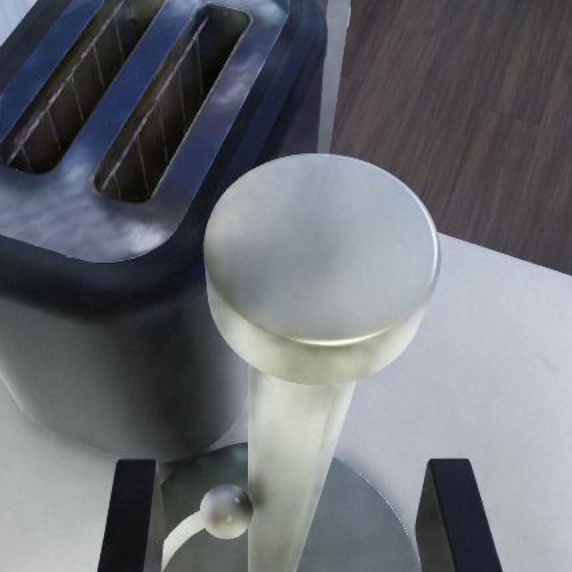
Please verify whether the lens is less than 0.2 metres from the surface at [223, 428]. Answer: nope
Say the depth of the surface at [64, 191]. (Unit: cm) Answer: 30.0 centimetres
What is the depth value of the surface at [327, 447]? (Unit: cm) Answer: 16.0 centimetres
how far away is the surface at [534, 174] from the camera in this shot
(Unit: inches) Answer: 70.2 inches
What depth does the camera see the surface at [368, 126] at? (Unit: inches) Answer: 72.6 inches
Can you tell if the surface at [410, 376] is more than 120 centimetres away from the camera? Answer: nope
